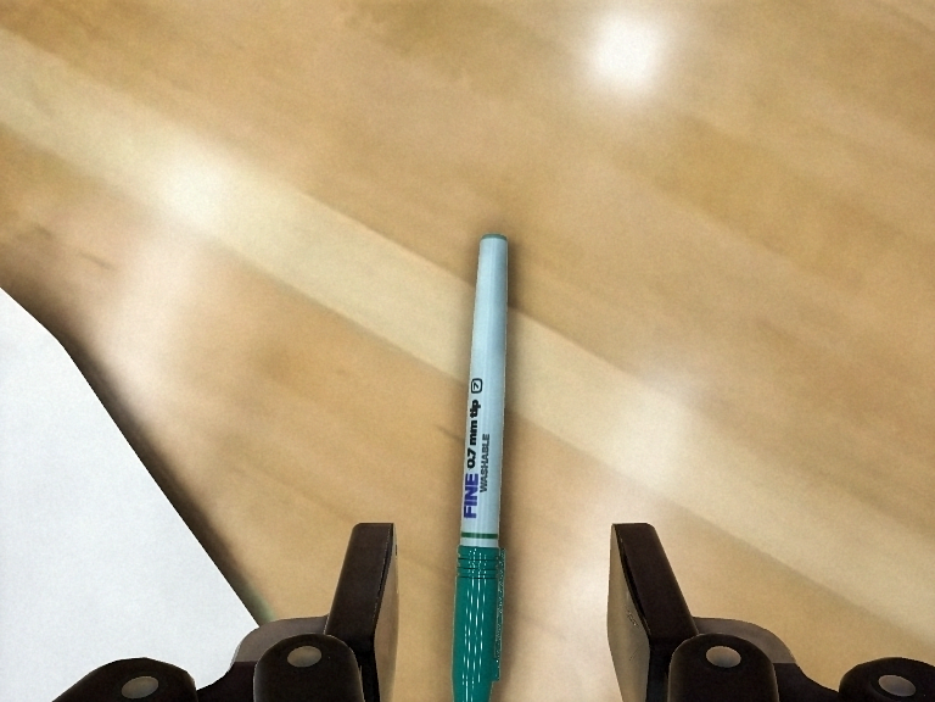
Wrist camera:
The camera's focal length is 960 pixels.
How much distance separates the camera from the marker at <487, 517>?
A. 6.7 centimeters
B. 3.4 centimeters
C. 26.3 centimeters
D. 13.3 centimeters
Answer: C.
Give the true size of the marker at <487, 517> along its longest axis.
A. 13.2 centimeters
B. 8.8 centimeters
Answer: B.
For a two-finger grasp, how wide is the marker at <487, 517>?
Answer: 1.0 centimeters
